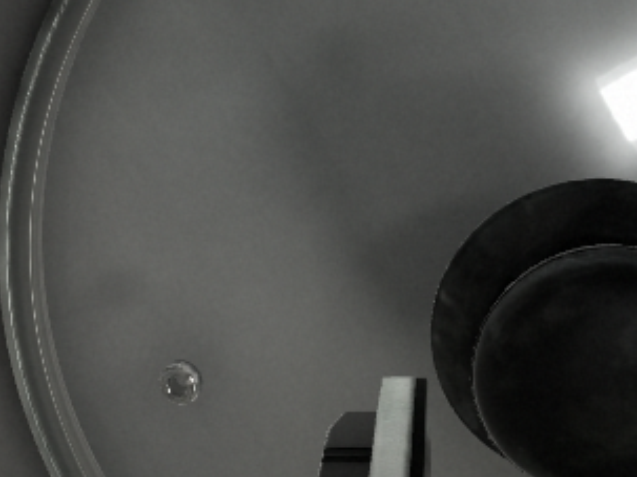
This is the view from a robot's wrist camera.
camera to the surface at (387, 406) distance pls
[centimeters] roughly 14.3 centimeters
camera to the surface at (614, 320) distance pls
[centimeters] roughly 17.4 centimeters
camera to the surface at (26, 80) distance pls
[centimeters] roughly 22.0 centimeters
